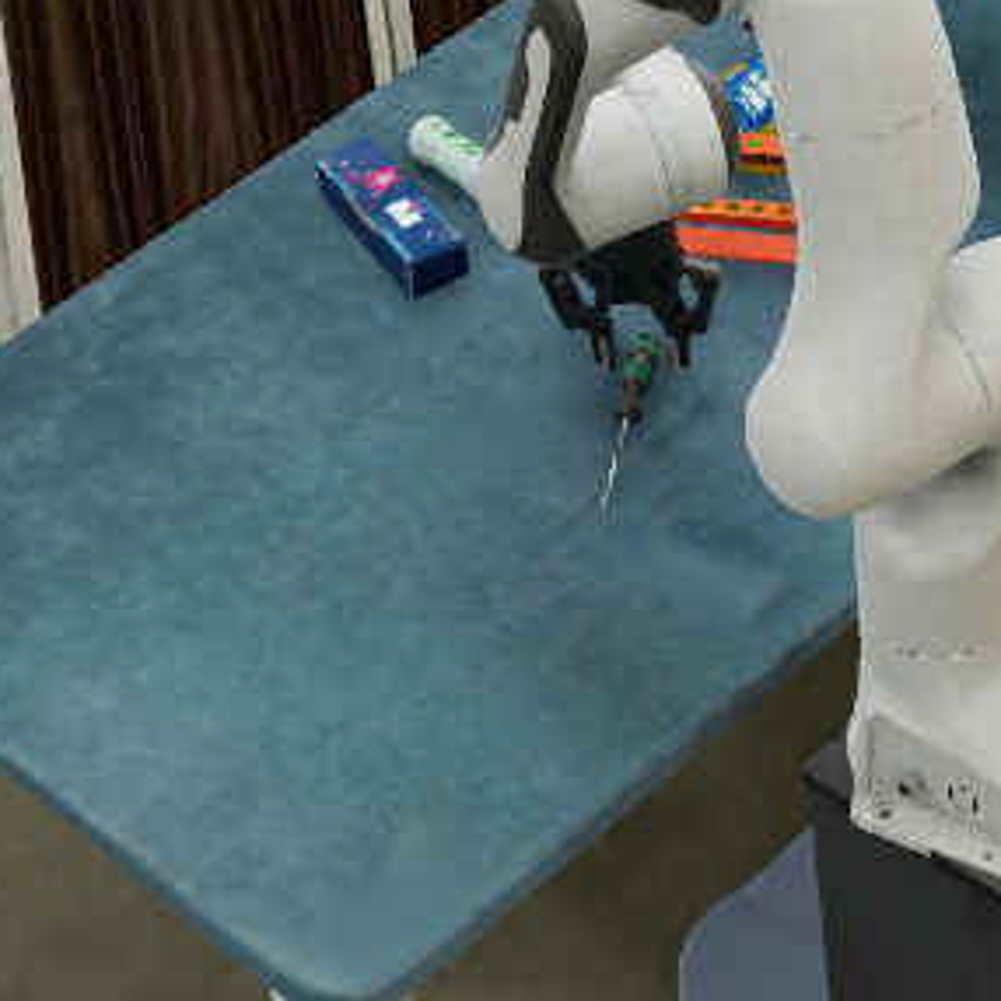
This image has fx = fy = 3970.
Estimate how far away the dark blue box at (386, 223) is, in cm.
309.4
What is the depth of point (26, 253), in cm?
352.7
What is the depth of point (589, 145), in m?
2.656
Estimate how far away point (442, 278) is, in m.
3.063
